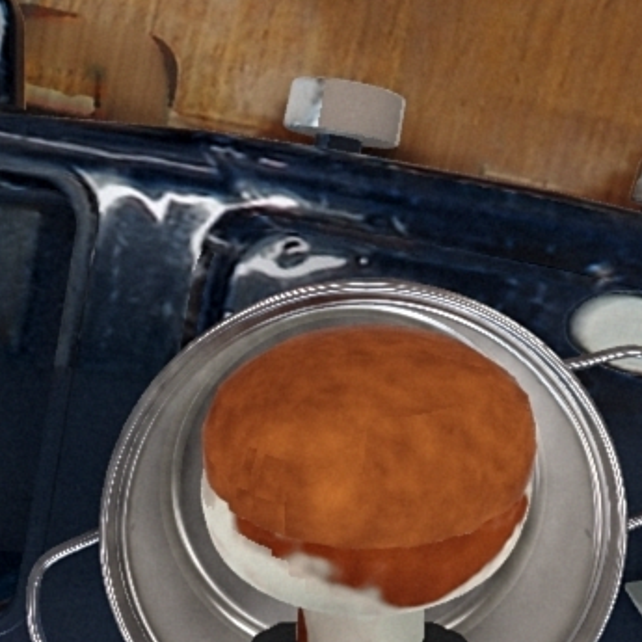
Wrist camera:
### the depth at the spot at pixel column 17, row 566 (centimetres)?
21.5

### Is the spot at pixel column 259, row 533 further back in the scene than the spot at pixel column 168, row 449? Write 1 for yes and 0 for no.
0

### Along the camera's optical axis, how much farther is the spot at pixel column 13, row 395 than the spot at pixel column 596, row 447 (centimetres)?
6.4

### hey which is further back, the spot at pixel column 252, row 348 or the spot at pixel column 2, row 579
spot at pixel column 2, row 579

